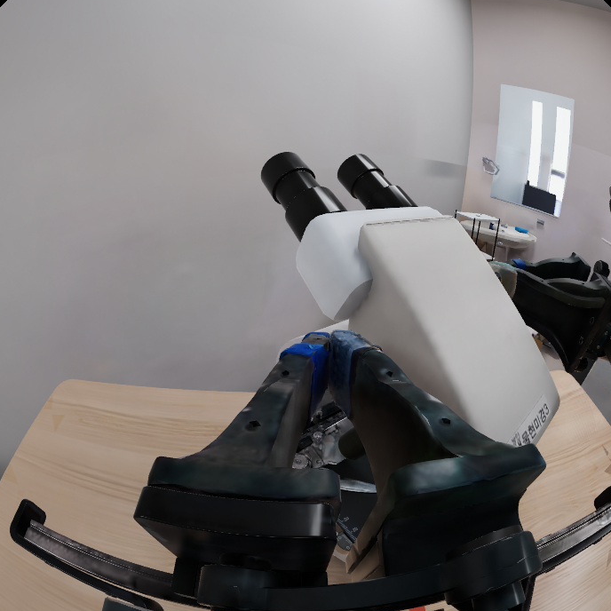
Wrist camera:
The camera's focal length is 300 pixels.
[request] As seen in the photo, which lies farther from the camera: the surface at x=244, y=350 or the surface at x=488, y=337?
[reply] the surface at x=244, y=350
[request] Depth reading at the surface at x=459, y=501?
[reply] approx. 3.7cm
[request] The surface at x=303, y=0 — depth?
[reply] approx. 69.3cm
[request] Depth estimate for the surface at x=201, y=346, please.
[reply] approx. 105.8cm
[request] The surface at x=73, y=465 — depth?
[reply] approx. 33.4cm
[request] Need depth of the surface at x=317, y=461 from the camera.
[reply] approx. 20.4cm
